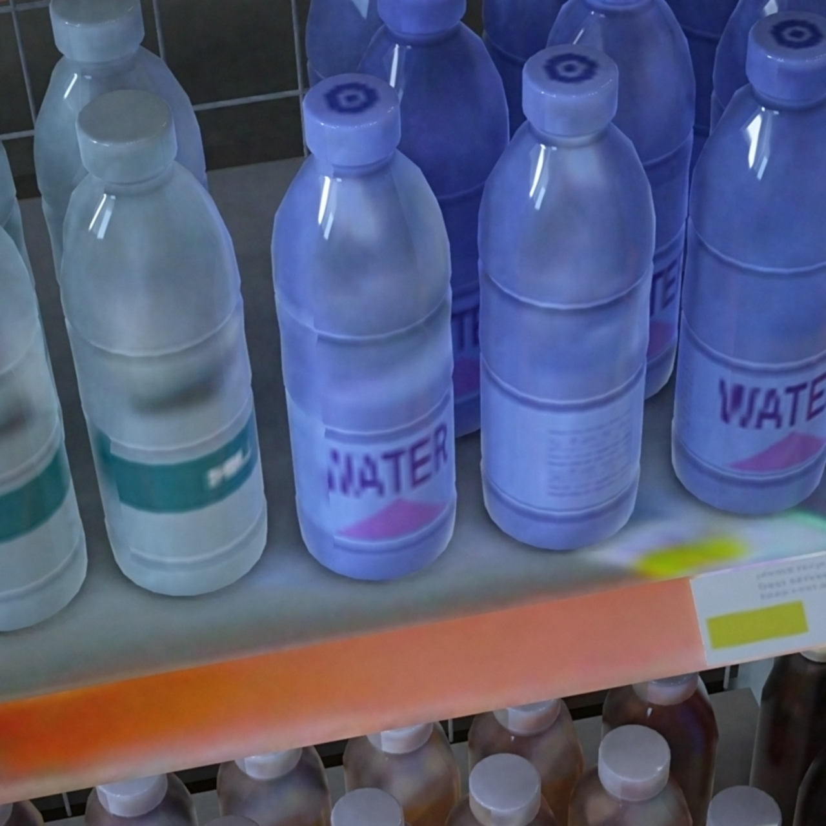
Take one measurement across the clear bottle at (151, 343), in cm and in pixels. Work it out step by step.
True size ≈ 5.9 cm
Edge pixels: (74, 359), (243, 325)
Size in the image = √((243 - 74)² + (359 - 325)²) = 172 px
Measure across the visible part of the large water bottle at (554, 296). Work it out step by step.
True size ≈ 5.9 cm
Edge pixels: (480, 294), (649, 299)
Size in the image = √((649 - 480)² + (299 - 294)²) = 169 px
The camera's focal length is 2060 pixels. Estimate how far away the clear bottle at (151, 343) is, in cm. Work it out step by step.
Distance from the camera = focal length × true size / size in the image = 2060 × 5.9 / 172 = 70.7 cm
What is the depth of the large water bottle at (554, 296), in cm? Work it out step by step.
Distance from the camera = focal length × true size / size in the image = 2060 × 5.9 / 169 = 71.9 cm
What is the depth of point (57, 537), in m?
0.753
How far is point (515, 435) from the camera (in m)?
0.754
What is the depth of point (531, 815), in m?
1.088
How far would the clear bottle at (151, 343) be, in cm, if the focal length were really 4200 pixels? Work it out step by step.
Distance from the camera = focal length × true size / size in the image = 4200 × 5.9 / 172 = 144.1 cm
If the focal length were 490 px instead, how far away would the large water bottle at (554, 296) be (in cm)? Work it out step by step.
Distance from the camera = focal length × true size / size in the image = 490 × 5.9 / 169 = 17.1 cm
